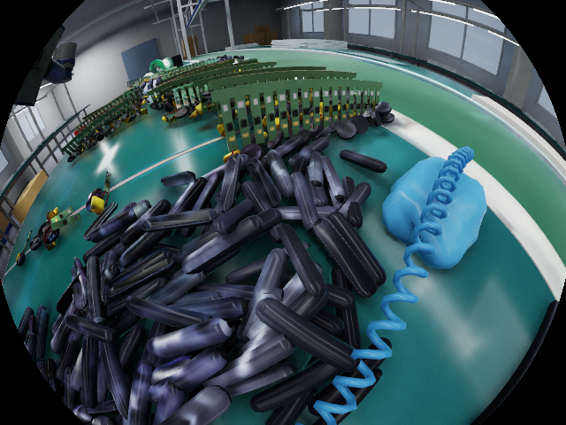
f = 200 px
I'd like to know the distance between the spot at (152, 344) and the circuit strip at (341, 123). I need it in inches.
5.3 in
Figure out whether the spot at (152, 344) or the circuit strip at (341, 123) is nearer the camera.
The spot at (152, 344)
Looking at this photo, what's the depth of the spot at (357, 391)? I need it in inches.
1.3 in
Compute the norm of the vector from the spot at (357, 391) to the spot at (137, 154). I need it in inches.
7.4 in
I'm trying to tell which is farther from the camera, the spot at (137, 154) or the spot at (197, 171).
The spot at (137, 154)
